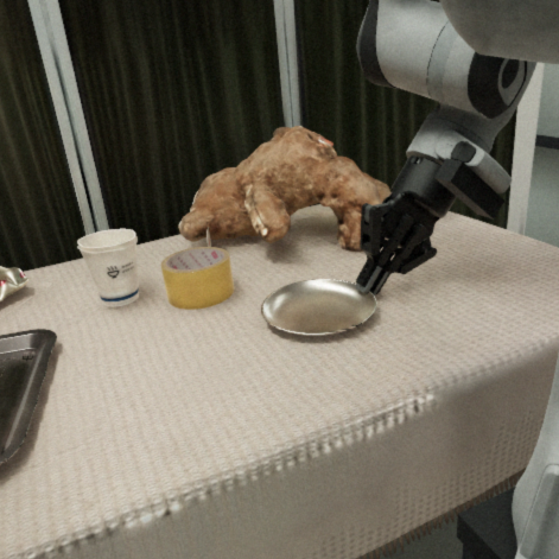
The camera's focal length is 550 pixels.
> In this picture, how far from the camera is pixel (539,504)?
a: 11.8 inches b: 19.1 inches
a: 11.8 inches
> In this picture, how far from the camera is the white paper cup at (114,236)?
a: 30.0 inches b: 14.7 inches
a: 30.0 inches
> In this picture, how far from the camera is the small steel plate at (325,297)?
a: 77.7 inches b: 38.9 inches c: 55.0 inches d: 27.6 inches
d: 27.6 inches
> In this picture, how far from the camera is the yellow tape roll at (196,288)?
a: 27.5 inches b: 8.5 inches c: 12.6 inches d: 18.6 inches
a: 27.5 inches
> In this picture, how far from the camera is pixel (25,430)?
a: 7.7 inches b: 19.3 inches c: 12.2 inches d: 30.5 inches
b: 19.3 inches
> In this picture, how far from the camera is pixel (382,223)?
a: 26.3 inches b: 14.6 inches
a: 26.3 inches
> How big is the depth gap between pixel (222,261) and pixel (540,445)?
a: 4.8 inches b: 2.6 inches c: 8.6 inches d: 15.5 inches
d: 15.5 inches
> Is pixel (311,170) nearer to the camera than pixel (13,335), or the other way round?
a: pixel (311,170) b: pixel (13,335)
b: pixel (13,335)
